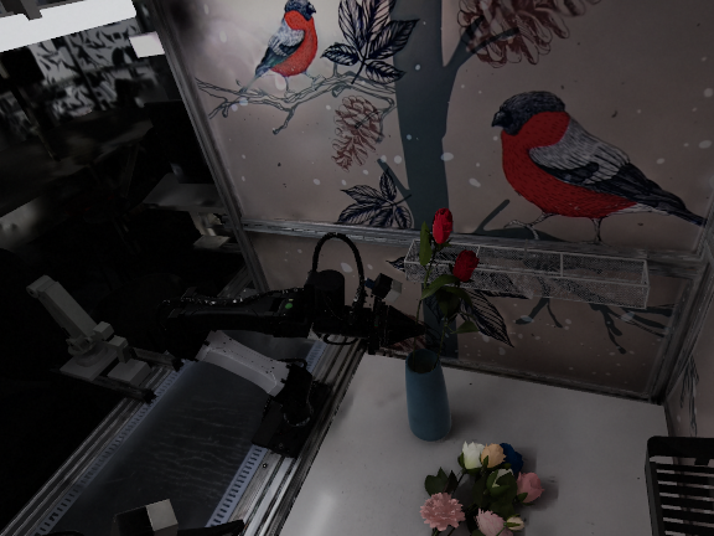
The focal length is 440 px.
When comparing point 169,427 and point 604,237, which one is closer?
point 604,237

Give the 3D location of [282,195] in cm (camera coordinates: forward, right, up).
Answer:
(107.5, -18.6, 18.0)

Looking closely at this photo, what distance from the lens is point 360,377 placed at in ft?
3.753

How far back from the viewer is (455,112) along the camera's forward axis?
2.648 ft

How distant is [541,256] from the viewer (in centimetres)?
86.7

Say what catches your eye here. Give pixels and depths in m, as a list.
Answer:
- pink carnation flowers (440,515): 0.785 m
- red rose (438,230): 0.669 m
- blue opaque vase (425,403): 0.891 m
- wire hanging basket (560,256): 0.839 m
- small pink rose (521,489): 0.818 m
- blue rose (511,462): 0.862 m

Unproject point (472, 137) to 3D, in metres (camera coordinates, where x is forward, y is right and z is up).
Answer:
(0.823, 0.218, 0.246)

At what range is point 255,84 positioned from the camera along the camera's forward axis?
920 millimetres

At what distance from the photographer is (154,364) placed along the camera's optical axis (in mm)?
1303

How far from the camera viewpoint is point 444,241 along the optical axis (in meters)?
0.676

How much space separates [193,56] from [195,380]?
839 millimetres

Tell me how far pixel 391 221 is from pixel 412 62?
345 millimetres

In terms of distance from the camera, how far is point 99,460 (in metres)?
1.073

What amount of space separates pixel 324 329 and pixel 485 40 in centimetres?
56.7

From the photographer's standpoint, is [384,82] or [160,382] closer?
[384,82]

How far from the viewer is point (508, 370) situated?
1.139 m

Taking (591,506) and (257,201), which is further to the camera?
(257,201)

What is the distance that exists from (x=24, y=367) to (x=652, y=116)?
2.078m
